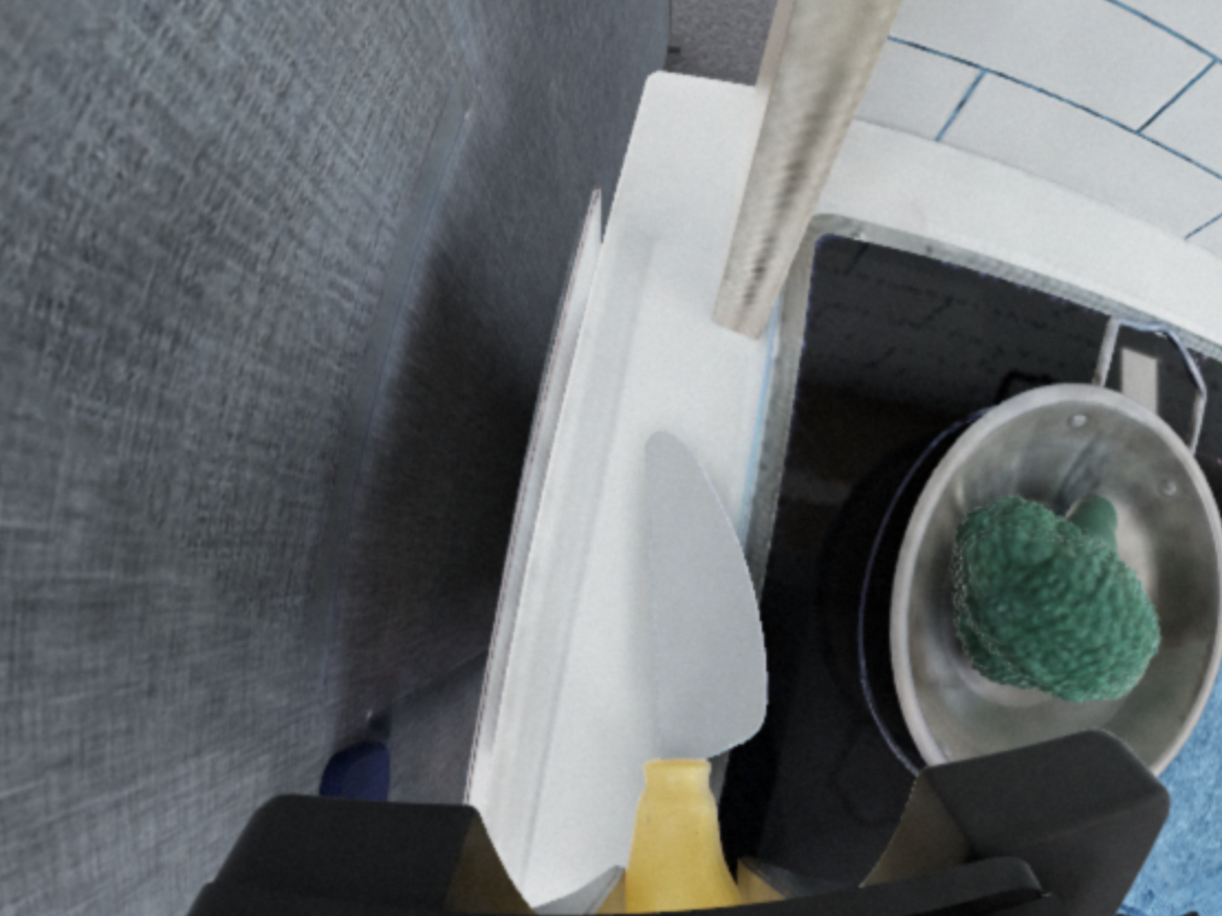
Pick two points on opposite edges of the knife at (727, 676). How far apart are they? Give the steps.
Physical size ≈ 2.4 cm
Opposite edges: (656, 673), (766, 678)
Apparent size = √((766 − 656)² + (678 − 673)²) = 110 px
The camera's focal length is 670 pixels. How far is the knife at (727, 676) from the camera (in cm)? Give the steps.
Distance from the camera = focal length × physical size ÷ apparent size = 670 × 2.4 ÷ 110 = 14.6 cm
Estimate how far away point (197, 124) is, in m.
0.105
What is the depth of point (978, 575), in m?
0.123
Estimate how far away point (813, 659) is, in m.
0.149
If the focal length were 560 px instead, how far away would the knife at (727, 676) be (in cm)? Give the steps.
Distance from the camera = focal length × physical size ÷ apparent size = 560 × 2.4 ÷ 110 = 12.2 cm
